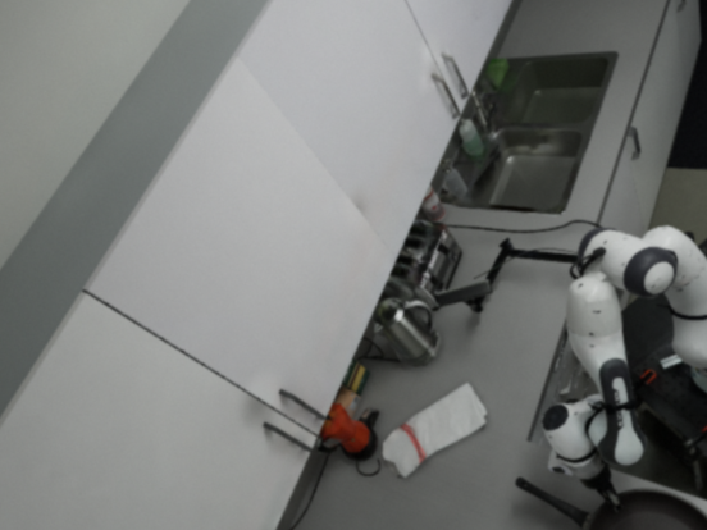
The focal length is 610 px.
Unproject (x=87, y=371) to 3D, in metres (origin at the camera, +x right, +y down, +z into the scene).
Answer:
(-0.450, 0.181, 1.028)

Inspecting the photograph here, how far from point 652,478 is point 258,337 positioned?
189.9cm

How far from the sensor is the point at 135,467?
44.70 inches

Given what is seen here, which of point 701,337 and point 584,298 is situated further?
point 701,337

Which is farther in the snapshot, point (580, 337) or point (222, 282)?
point (580, 337)

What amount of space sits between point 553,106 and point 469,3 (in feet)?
3.156

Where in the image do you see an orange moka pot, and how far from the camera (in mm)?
[336,419], 1891 mm

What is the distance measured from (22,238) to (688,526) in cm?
164.0

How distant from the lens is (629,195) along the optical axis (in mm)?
2527

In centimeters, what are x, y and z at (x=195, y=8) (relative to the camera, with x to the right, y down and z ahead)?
(-36.9, -59.9, 140.5)

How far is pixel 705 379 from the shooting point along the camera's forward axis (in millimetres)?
1644

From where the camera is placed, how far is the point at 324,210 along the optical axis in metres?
1.467

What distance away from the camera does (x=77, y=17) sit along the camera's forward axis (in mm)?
1236

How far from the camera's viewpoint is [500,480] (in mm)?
1804

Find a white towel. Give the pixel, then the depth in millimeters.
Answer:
(420, 433), 1975 millimeters

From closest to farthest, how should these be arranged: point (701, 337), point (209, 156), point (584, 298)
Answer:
point (209, 156), point (584, 298), point (701, 337)

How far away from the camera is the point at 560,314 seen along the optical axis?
6.504ft

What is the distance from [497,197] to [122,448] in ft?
6.148

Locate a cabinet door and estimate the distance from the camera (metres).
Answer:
(237,176), 1.231 metres

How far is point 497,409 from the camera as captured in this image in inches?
75.47

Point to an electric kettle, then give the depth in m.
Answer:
(409,347), 2.029 m
